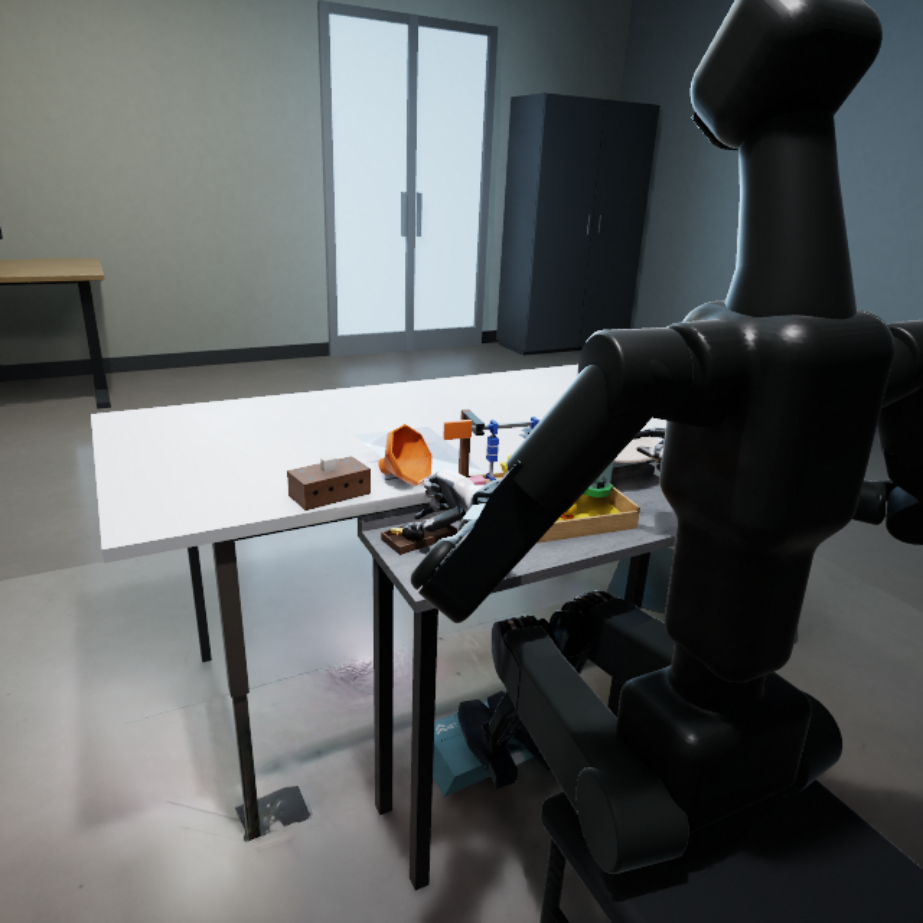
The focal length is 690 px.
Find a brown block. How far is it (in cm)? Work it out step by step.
Location: (348, 482)
Endpoints: (288, 491), (370, 469)
Apparent span = √((370 - 288)² + (491 - 469)²) = 85 px
Actual span ≈ 15.1 cm
Distance = focal length · actual span / apparent span = 690 · 15.1 / 85 = 122.6 cm
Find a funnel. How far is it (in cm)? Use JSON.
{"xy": [401, 463], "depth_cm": 137.6}
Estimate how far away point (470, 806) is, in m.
1.542
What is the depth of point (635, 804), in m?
0.909
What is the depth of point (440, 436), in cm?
158.0
